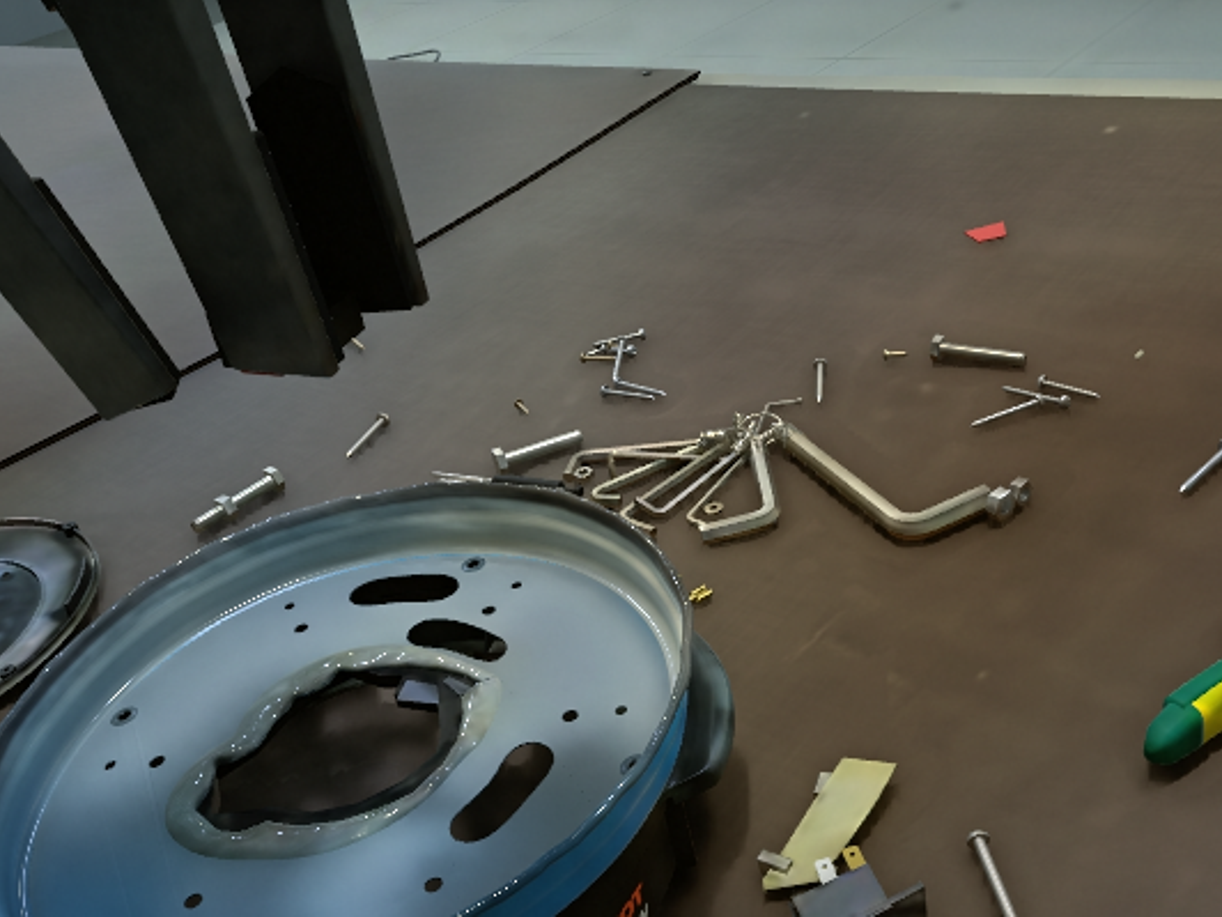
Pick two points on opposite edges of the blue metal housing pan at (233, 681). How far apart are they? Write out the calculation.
True span: about 23.7 cm
Edges: (20, 698), (686, 698)
Span in the image = 686 - 20 = 666 px
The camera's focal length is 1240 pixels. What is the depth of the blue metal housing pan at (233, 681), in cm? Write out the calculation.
Depth = focal length * true span / span in the image = 1240 * 23.7 / 666 = 44.1 cm
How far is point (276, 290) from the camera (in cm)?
25.4
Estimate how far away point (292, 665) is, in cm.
46.5
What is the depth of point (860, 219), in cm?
84.3
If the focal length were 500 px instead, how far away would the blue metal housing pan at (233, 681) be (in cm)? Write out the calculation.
Depth = focal length * true span / span in the image = 500 * 23.7 / 666 = 17.8 cm
